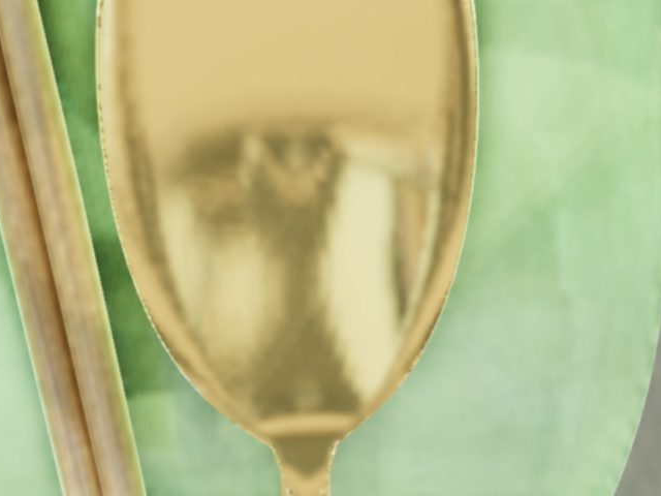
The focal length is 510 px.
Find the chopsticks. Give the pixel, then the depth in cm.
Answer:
(43, 254), 6.7 cm

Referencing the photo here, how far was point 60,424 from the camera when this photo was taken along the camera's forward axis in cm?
7.4

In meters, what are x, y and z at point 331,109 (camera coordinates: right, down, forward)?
(0.000, -0.016, 0.060)

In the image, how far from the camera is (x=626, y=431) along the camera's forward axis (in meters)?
0.10

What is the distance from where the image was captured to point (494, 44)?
0.228ft

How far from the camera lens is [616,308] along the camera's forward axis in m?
0.09

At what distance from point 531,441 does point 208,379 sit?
7.2 centimetres

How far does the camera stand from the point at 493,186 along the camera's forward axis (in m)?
0.08

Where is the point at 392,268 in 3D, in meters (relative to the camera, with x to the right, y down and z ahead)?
(0.008, 0.002, 0.062)

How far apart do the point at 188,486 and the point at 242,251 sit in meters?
0.06

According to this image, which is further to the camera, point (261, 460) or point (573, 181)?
point (261, 460)

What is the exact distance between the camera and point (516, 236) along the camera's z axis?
0.08 meters

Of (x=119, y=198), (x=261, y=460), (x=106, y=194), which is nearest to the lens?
(x=119, y=198)

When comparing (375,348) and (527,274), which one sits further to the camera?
(527,274)

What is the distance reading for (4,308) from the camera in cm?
8.1

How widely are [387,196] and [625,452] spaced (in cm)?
7.6

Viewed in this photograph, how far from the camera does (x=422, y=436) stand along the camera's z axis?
0.332 ft

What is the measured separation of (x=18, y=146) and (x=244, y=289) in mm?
33
